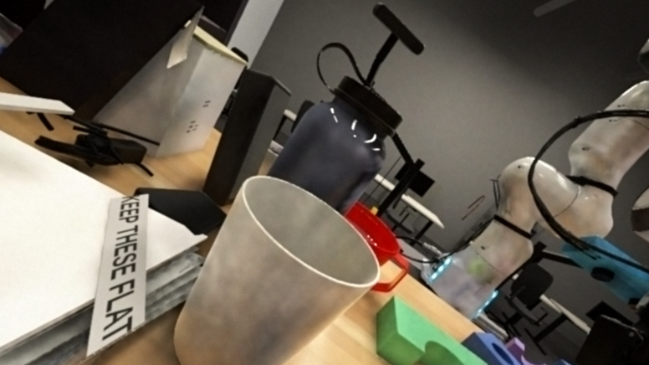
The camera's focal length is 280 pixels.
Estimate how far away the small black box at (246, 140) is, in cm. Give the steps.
Physical size: about 16.2 cm
Endpoints: (222, 206), (270, 75)
Apparent size = sqrt((270 - 222)^2 + (206 - 75)^2) = 140 px
Distance = focal length * physical size / apparent size = 280 * 16.2 / 140 = 32.4 cm
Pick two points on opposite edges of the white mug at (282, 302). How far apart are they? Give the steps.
Physical size: about 7.9 cm
Endpoints: (204, 263), (329, 326)
Apparent size = sqrt((329 - 204)^2 + (326 - 263)^2) = 140 px
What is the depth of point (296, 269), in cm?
12.9
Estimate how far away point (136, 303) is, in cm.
13.6
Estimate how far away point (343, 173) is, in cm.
24.8
